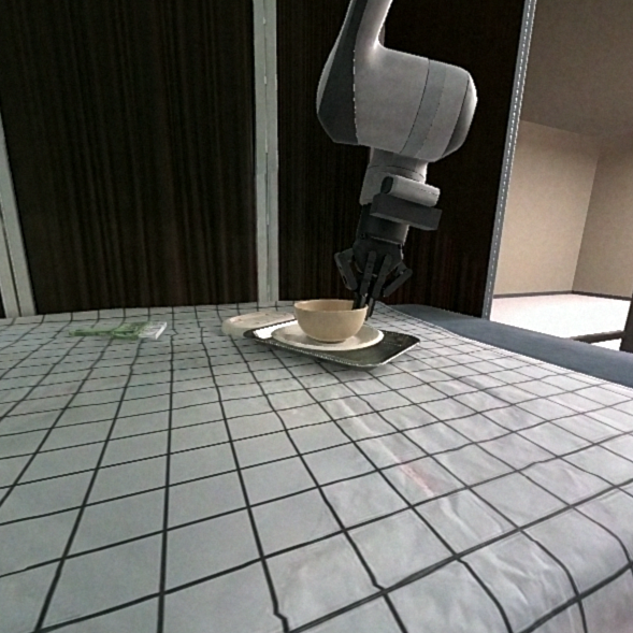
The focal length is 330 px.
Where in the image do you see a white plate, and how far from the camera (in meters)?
[295,335], 0.559 meters

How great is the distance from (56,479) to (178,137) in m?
0.712

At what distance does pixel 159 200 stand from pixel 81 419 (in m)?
0.569

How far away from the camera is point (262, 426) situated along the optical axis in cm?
29.2

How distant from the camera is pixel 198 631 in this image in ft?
0.434

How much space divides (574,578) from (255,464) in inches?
7.60

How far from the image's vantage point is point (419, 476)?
229 mm

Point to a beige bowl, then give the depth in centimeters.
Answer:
(346,321), 47.1 centimeters

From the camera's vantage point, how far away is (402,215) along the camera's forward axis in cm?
43.3

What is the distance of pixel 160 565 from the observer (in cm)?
16.1

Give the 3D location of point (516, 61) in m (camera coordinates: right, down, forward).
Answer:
(0.464, -0.590, 0.786)

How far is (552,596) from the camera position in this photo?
15.2 cm

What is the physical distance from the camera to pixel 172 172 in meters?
0.727

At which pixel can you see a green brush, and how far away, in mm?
(158, 328), 600 mm

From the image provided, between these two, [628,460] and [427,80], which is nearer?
[628,460]

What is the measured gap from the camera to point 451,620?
13.8 centimetres

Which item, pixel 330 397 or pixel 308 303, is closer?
pixel 330 397

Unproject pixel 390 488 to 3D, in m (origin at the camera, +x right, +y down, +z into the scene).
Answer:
(0.050, 0.116, 0.218)

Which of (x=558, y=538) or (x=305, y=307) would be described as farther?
(x=305, y=307)

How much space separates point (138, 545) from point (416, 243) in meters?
1.027
